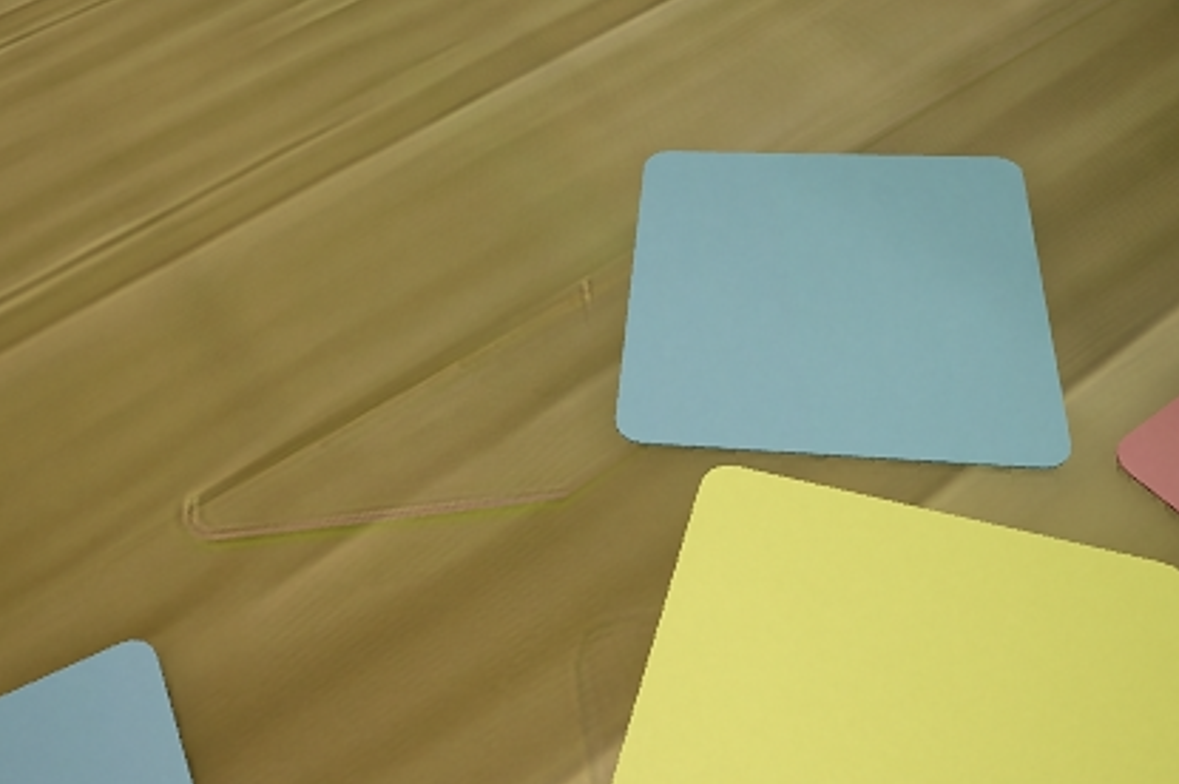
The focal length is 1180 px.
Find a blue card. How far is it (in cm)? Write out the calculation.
Pixel: (828, 322)
Edge pixels: (630, 290), (1047, 314)
Span in pixels = sqrt((1047 - 630)^2 + (314 - 290)^2) = 418 px
Real span ≈ 7.8 cm
Depth = focal length * real span / span in pixels = 1180 * 7.8 / 418 = 22.0 cm
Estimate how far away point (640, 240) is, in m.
0.25
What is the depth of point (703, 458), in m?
0.21
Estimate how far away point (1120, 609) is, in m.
0.18
